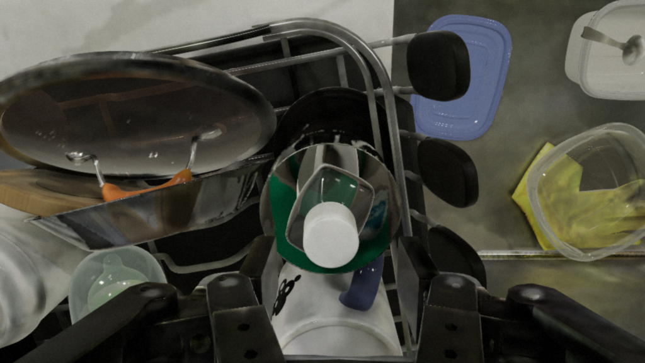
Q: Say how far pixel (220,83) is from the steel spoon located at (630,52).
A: 21.6 inches
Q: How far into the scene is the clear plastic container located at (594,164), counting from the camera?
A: 23.9 inches
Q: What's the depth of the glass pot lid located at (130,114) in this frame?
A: 8.2 inches
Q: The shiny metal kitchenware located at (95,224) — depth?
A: 8.0 inches
